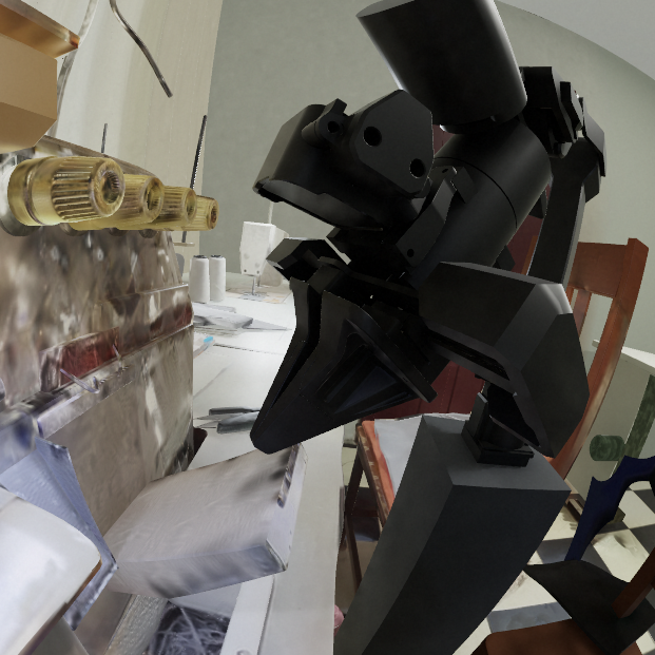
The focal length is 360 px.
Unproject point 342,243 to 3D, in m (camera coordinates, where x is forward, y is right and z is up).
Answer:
(0.162, 0.007, 0.039)

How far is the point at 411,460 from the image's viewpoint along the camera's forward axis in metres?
0.410

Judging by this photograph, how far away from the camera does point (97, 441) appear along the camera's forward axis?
0.136 meters

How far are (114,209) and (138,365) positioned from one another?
11.3cm

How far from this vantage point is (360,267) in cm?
17.2

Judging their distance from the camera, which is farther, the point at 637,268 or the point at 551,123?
the point at 637,268

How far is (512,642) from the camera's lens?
332mm

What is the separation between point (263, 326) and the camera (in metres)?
0.649

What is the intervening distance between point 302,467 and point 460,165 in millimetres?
158

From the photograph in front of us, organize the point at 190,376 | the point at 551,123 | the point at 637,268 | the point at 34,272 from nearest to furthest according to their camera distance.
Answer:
the point at 34,272, the point at 551,123, the point at 190,376, the point at 637,268

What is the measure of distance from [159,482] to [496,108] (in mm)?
250

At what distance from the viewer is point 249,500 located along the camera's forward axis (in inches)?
5.05

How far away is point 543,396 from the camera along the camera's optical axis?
0.246 ft

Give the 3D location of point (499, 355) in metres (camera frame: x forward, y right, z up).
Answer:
(0.070, 0.036, -0.006)

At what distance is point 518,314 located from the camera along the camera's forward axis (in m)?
0.070

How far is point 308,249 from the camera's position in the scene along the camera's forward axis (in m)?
0.198

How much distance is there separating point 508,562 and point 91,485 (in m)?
0.397

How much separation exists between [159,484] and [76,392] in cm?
8.3

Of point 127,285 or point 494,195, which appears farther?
point 127,285

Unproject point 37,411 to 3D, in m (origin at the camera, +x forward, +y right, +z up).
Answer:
(0.096, -0.104, -0.029)

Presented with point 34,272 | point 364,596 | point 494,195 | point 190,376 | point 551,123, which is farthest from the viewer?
point 364,596

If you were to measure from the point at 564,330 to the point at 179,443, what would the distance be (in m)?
0.256
